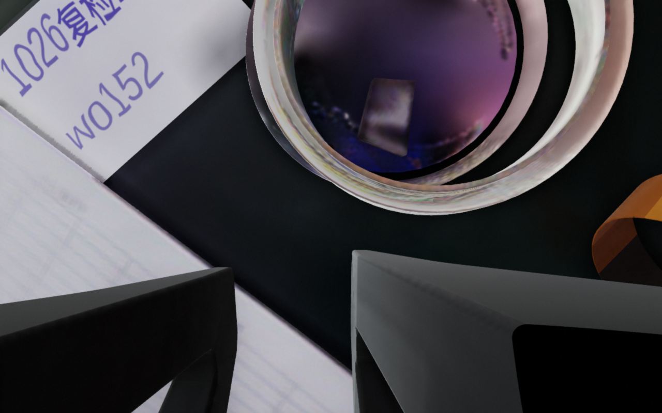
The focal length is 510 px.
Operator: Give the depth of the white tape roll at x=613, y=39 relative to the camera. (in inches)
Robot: ~4.9 inches.
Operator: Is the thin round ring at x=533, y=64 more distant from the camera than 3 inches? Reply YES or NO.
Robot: YES.
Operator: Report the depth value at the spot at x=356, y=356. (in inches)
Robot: ~2.7 inches.
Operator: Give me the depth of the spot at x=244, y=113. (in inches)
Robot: ~6.3 inches.
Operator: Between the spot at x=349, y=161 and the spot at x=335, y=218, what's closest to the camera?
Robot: The spot at x=349, y=161.
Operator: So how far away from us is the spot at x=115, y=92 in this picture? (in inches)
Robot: ~6.4 inches.
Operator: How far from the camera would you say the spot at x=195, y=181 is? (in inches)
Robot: ~6.4 inches.
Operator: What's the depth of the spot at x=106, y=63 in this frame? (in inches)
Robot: ~6.4 inches.
